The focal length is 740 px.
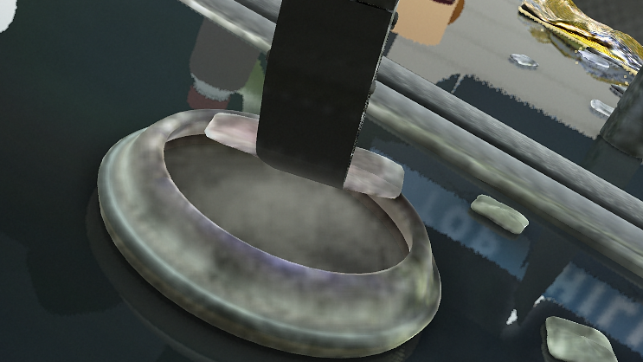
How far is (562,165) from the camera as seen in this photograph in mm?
438

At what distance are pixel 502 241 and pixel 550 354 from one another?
0.074m

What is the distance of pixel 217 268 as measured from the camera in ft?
0.660

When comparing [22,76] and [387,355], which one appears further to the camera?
[22,76]

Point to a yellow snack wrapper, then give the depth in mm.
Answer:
[562,18], 946 mm

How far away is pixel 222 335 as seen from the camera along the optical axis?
0.663 ft

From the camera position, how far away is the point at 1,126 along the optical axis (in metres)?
0.246

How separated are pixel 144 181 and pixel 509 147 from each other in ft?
0.872

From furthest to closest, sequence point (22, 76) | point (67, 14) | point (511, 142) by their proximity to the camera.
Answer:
point (511, 142) → point (67, 14) → point (22, 76)

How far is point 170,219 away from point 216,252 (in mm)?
17

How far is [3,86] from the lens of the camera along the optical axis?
26.9cm

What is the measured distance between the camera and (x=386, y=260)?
26.0cm

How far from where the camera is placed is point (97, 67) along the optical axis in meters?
0.313

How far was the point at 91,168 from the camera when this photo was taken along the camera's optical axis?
24.6 centimetres

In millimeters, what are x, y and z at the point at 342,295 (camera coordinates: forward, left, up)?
(208, -6, -32)

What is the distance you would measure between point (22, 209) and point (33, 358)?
0.059 metres

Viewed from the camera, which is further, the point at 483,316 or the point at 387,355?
the point at 483,316

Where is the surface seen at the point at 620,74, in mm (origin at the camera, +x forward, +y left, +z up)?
(834, -337, 119)
